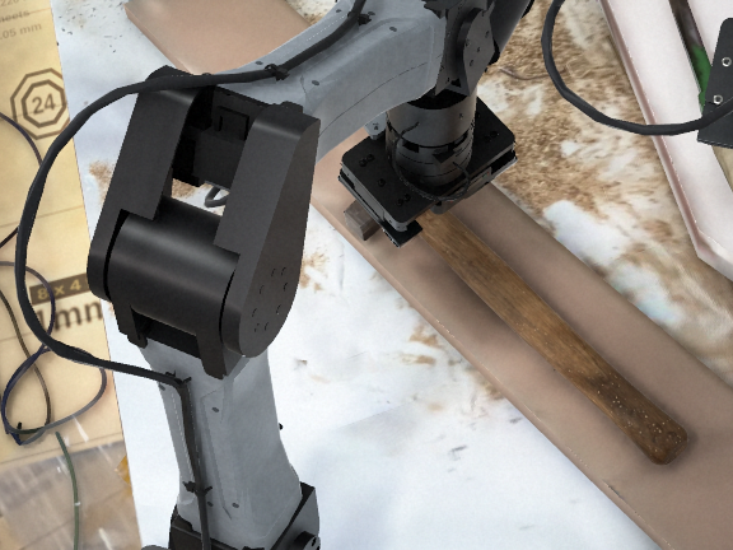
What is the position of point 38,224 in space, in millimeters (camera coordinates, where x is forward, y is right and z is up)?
(3073, -503, 77)

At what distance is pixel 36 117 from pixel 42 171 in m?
2.252

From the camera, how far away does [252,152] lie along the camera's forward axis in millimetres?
980

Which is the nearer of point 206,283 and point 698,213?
point 206,283

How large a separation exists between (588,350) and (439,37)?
1.013 ft

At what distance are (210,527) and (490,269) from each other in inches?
12.73

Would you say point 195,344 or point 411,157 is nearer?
point 195,344

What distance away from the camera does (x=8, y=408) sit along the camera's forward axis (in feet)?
9.563

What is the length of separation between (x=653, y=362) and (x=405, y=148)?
241mm

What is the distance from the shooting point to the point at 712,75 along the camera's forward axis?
3.478 feet

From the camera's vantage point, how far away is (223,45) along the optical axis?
1.561 metres

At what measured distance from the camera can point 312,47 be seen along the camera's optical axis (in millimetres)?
1050

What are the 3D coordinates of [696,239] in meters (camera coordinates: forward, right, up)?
(1.419, 0.234, 0.025)

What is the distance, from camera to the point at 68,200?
3089mm

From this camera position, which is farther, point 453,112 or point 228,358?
point 453,112

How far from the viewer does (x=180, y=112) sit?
99.4 centimetres

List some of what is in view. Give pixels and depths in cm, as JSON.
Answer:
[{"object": "hammer", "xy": [626, 413], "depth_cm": 133.1}]

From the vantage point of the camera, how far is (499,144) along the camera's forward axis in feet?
4.361
